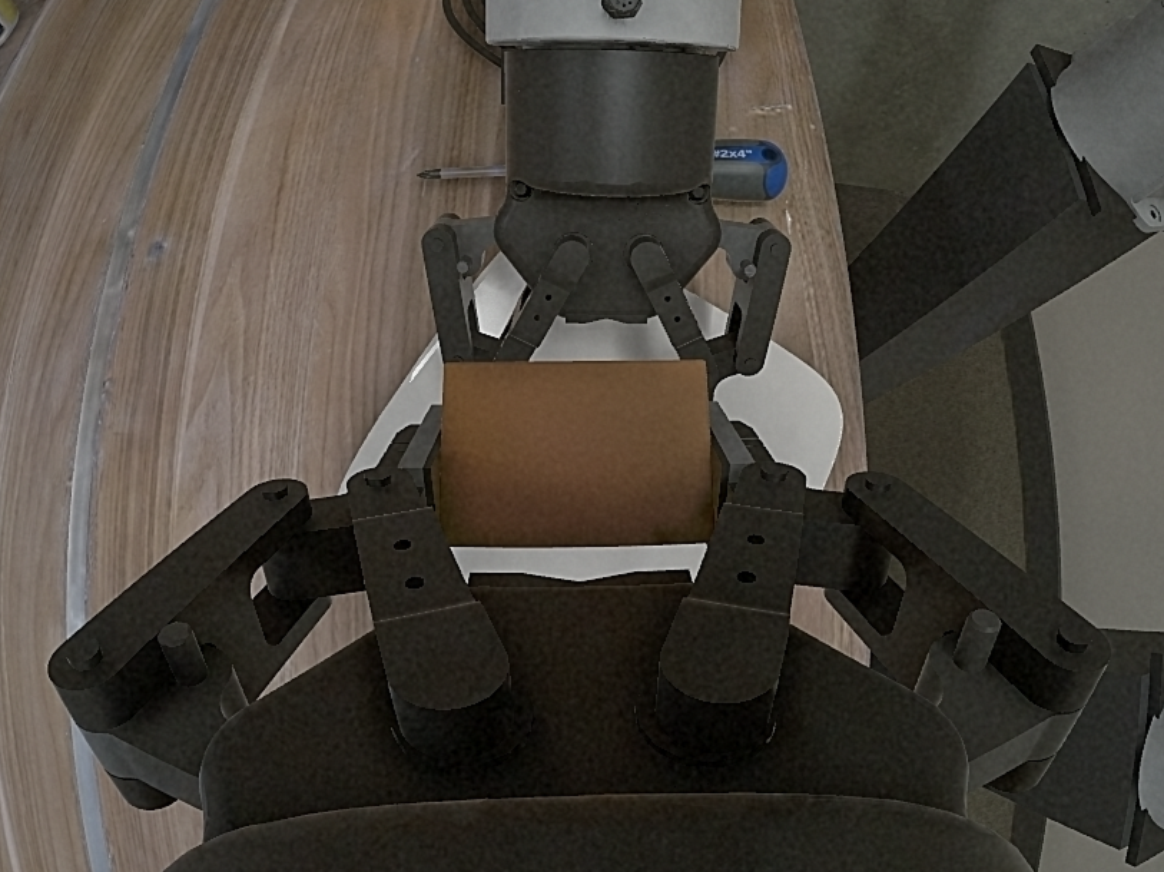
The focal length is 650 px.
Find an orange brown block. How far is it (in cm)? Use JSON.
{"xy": [652, 478], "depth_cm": 12.5}
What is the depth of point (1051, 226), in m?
0.439
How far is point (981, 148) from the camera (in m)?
0.522
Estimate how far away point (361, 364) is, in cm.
33.9
